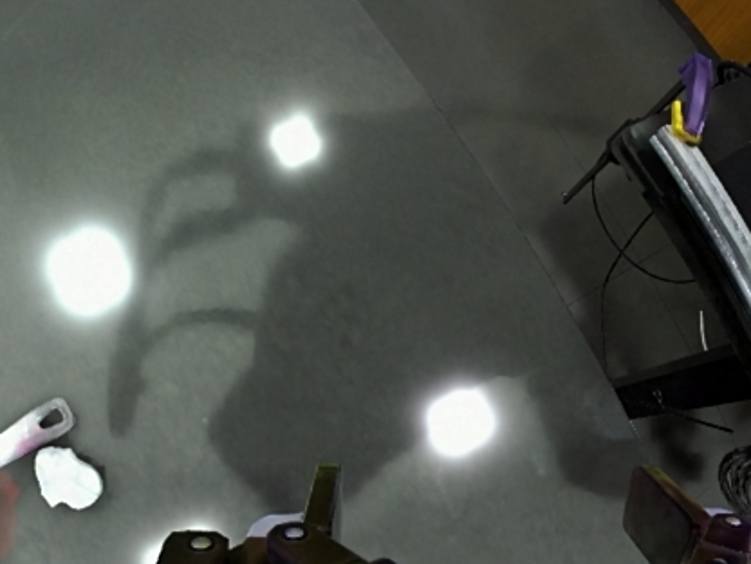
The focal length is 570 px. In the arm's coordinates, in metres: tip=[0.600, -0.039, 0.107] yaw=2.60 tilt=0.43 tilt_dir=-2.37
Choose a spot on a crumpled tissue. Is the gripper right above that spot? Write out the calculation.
Crumpled tissue: pixel (67, 469)
Spot straight below the gripper: (407, 470)
Offset right in the image ≈ -0.181 m
Offset up in the image ≈ -0.010 m
Image right, in the arm's axes = (cos(yaw), sin(yaw)) = (cos(2.60), sin(2.60)) = (-0.857, 0.516)
Image up, in the arm's axes = (-sin(yaw), cos(yaw)) = (-0.516, -0.857)
Move = offset right × image right + offset up × image up = -0.181 × (-0.857, 0.516) + (-0.010) × (-0.516, -0.857) = (0.160, -0.085) m
New position = tip + move = (0.600, -0.039) + (0.160, -0.085) = (0.760, -0.124) m
Distance to move = √(0.160² + (-0.085)²) = 0.181 m
Lined up (within 0.02 m)? 0.181 ≥ 0.02, so no
